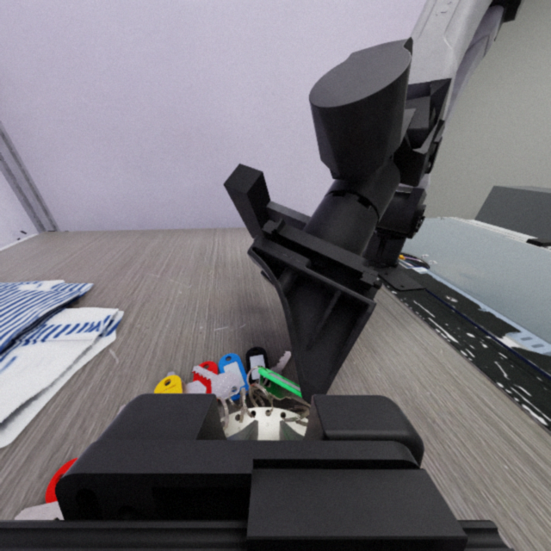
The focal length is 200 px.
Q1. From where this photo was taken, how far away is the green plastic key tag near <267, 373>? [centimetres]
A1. Looks like 15.2 cm.

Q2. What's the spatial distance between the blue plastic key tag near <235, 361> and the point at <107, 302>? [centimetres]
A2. Somewhere around 21.3 cm.

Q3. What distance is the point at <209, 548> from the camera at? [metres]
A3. Around 0.028 m.

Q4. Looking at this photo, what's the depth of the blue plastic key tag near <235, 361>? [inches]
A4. 8.0 in or so.

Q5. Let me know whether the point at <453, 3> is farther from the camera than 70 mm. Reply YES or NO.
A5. YES.

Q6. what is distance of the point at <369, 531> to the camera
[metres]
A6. Approximately 0.026 m.

